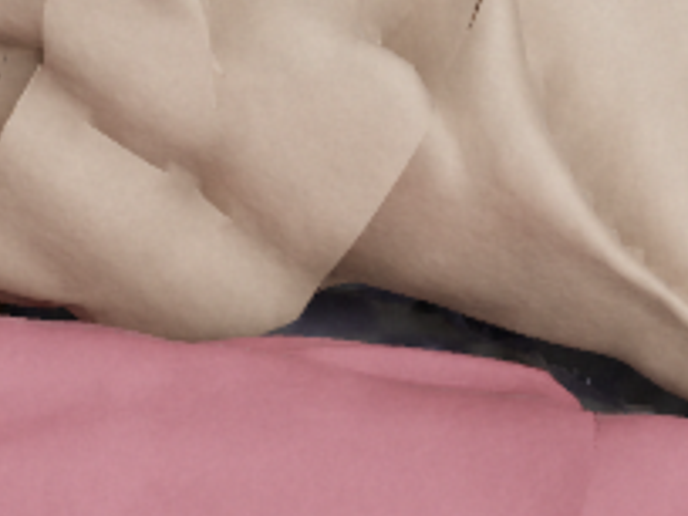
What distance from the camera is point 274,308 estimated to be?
52.1cm

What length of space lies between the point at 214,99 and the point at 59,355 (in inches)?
1.95

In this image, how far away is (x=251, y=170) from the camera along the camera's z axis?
0.51 meters

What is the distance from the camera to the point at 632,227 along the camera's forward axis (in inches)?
20.04

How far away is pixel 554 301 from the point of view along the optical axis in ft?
1.68

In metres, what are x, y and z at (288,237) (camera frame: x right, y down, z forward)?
(-0.008, -0.003, 0.514)

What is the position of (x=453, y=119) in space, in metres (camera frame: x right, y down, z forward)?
(0.015, -0.019, 0.502)

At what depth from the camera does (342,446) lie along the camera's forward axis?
46.9 centimetres

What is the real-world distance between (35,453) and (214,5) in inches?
3.01

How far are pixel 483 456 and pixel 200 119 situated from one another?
7.2 cm

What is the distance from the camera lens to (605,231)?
0.50 metres

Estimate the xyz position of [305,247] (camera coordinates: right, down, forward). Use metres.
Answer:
(-0.006, -0.001, 0.514)

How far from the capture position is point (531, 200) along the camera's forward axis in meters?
0.50

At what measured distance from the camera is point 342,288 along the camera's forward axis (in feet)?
1.87

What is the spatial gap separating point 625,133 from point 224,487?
0.08 meters

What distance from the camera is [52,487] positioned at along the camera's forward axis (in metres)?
0.47
